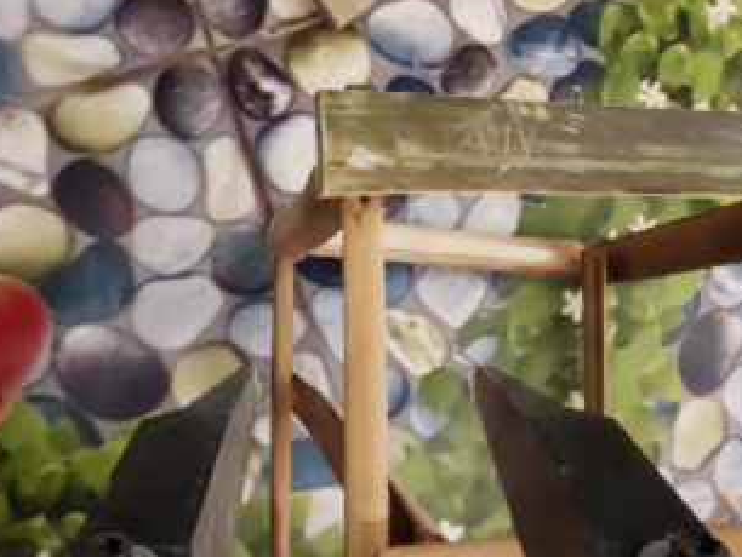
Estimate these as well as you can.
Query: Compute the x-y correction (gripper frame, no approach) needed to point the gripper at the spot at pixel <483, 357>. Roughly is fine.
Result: Right 0.09 meters, then down 0.11 meters.
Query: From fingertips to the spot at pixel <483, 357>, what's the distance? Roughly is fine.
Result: 0.30 meters.
